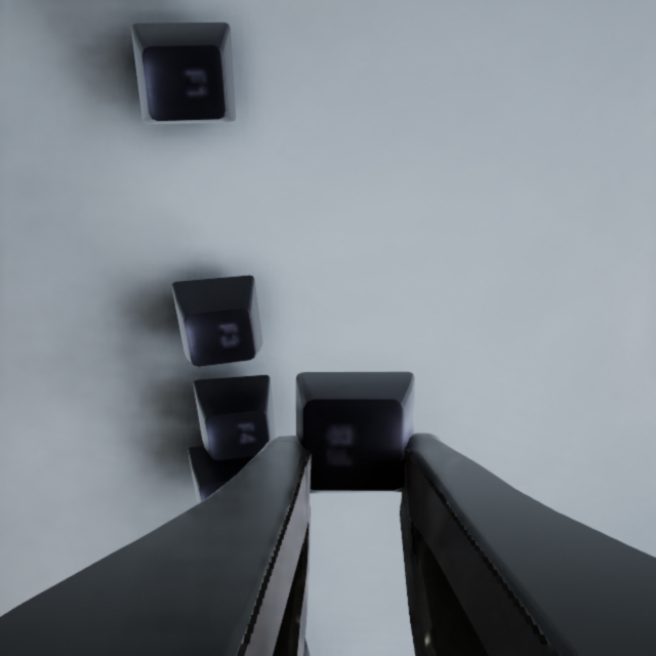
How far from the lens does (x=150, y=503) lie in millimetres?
186

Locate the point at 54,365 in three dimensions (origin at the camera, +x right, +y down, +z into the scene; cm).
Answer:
(-6.3, 0.9, 16.5)

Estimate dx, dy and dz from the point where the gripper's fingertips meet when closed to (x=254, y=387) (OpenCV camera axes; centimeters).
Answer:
(-2.0, -0.8, 5.3)

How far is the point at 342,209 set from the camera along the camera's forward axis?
0.151 meters

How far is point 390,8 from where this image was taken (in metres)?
0.134

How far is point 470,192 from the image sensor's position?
15.1cm

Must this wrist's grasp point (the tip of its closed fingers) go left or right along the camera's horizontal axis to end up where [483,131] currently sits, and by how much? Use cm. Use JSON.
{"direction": "right", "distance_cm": 2.7}

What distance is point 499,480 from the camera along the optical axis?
0.077m

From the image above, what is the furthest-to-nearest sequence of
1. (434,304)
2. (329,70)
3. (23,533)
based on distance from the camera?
1. (23,533)
2. (434,304)
3. (329,70)

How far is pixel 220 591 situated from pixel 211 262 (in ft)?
0.372

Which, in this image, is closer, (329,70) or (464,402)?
(329,70)

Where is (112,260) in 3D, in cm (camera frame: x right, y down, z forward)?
(-4.6, -1.4, 15.4)

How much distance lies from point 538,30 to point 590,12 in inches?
0.40

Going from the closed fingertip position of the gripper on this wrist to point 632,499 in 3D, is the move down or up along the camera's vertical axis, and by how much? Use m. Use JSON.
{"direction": "down", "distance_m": 0.026}

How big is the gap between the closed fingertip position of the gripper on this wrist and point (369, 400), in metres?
0.017

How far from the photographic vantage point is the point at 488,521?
6.3 centimetres

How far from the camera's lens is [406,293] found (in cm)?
16.2

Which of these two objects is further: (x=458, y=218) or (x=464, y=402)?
(x=464, y=402)

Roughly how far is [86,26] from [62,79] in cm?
1.1

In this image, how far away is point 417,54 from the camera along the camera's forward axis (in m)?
0.138

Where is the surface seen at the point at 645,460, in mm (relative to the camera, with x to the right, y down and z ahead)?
(84, 35, 189)

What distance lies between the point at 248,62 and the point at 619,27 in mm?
71

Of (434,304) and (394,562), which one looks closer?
(434,304)

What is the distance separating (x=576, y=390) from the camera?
0.580 feet

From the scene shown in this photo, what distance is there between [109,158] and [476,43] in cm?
7.5

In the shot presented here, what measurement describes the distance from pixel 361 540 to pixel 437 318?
0.070 metres

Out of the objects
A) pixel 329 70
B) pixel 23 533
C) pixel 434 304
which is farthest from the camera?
pixel 23 533
